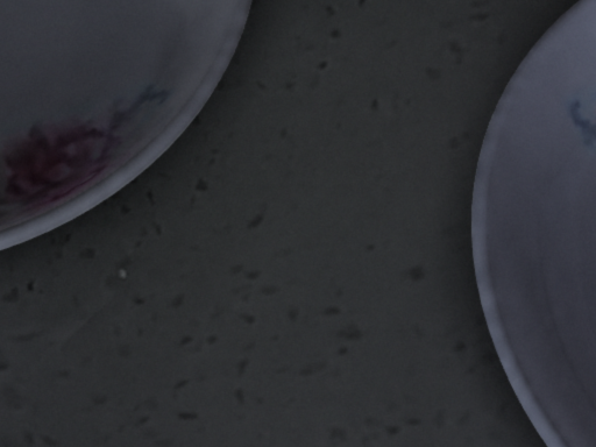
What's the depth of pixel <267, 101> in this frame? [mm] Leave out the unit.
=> 313
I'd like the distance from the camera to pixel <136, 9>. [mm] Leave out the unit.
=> 314
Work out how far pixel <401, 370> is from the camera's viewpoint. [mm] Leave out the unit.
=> 283
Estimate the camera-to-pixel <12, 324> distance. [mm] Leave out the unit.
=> 286
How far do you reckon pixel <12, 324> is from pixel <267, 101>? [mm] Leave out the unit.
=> 75
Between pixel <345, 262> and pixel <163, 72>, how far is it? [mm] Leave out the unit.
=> 56
